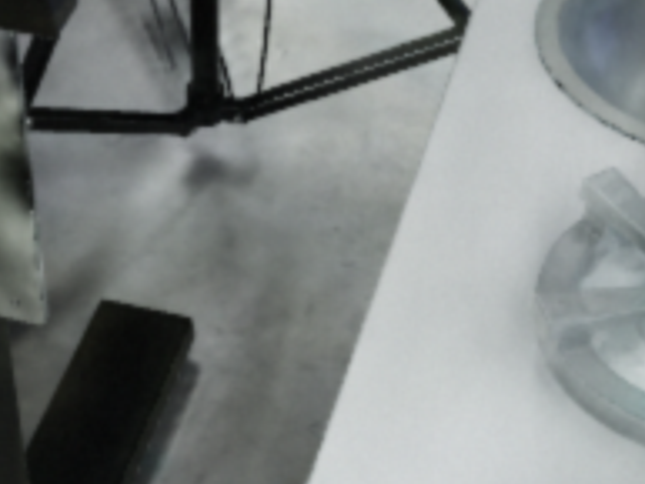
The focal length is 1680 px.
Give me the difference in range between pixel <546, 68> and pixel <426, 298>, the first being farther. 10.9cm
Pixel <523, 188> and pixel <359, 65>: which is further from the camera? pixel <359, 65>
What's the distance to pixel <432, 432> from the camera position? 58.6cm
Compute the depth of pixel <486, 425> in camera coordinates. 59.0cm
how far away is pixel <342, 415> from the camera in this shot 59.0cm
